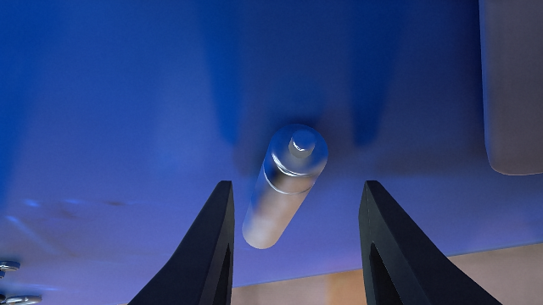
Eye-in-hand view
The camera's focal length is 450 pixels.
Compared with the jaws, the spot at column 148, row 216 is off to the left.
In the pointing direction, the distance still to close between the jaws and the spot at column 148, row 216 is 0.023 metres.
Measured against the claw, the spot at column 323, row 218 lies right.
